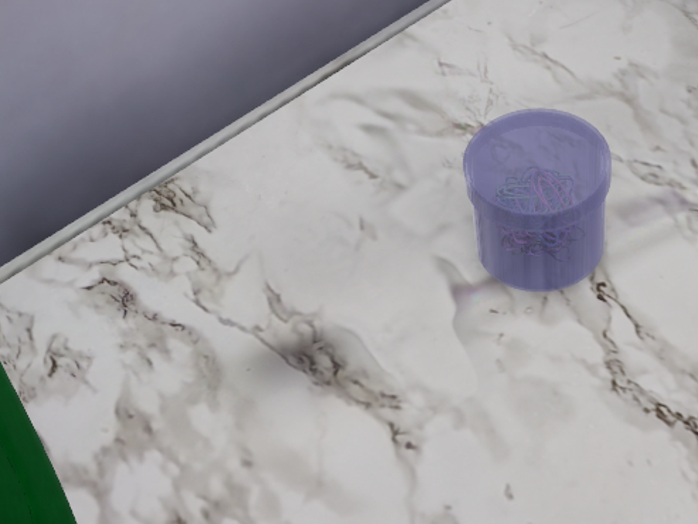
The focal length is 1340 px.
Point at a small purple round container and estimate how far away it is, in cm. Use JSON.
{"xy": [527, 249], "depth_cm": 51.7}
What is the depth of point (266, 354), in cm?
53.5
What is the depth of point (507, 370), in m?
0.516
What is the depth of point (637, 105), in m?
0.599
